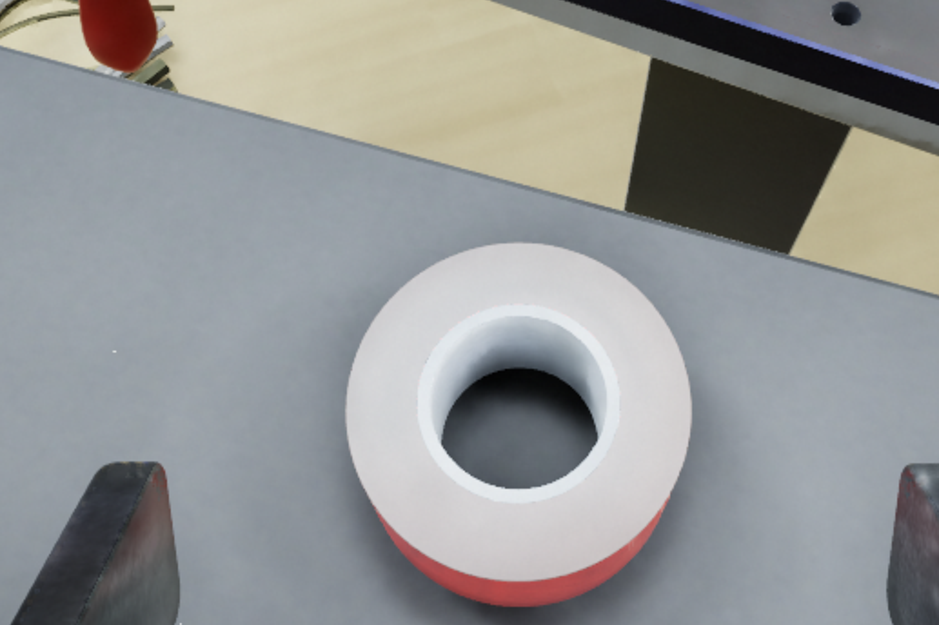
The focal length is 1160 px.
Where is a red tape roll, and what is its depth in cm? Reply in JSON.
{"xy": [614, 495], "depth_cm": 16.5}
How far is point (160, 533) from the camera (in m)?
0.132
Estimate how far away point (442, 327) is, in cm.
17.8
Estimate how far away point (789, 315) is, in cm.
20.5
